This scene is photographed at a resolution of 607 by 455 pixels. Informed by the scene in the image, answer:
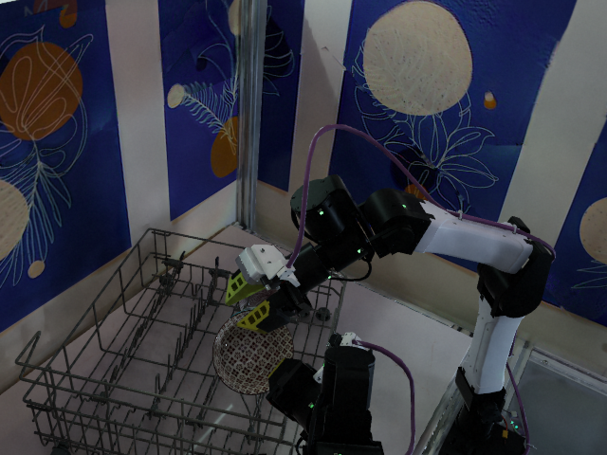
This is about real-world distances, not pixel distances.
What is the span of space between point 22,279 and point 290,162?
2.274 feet

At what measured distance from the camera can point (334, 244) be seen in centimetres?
76.2

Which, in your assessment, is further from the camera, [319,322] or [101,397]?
[319,322]

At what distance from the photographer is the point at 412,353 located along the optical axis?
4.218 feet

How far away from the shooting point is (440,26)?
3.675 feet

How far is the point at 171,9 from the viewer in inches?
44.32

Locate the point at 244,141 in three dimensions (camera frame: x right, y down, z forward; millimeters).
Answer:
(-153, -221, 1496)

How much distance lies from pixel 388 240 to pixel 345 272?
2.732ft

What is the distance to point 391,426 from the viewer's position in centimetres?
112.8

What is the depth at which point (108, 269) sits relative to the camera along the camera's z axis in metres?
1.262

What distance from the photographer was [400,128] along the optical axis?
1271 mm

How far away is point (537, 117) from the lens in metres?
1.102

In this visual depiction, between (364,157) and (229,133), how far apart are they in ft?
1.153

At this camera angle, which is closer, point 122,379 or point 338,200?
point 338,200

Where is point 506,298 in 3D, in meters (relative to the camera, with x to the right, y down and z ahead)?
(0.298, 0.104, 0.850)

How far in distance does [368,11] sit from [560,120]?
434 mm

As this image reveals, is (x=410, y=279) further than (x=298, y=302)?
Yes
